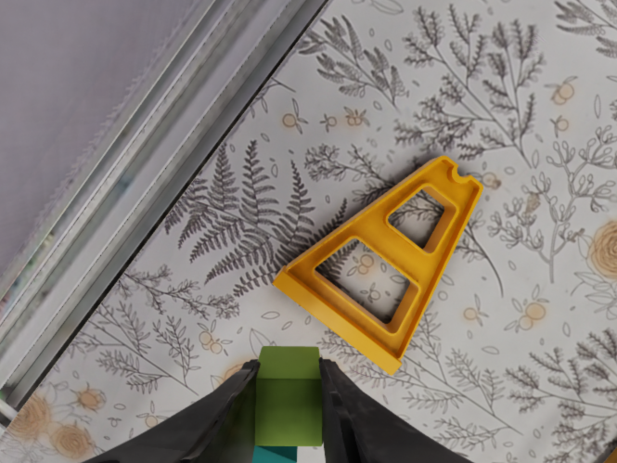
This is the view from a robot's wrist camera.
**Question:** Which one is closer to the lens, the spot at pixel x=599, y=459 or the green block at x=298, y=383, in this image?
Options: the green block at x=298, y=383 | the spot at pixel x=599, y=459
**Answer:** the green block at x=298, y=383

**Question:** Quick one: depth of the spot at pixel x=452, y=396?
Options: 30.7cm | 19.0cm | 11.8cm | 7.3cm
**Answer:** 19.0cm

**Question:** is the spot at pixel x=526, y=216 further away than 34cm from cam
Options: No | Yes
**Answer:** No

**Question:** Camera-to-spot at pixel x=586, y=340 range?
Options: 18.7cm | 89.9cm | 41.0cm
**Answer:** 18.7cm

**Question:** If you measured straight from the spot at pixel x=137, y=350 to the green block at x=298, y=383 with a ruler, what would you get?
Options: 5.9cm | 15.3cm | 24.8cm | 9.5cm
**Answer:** 15.3cm

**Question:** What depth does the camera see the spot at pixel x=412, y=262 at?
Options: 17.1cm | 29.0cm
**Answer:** 17.1cm

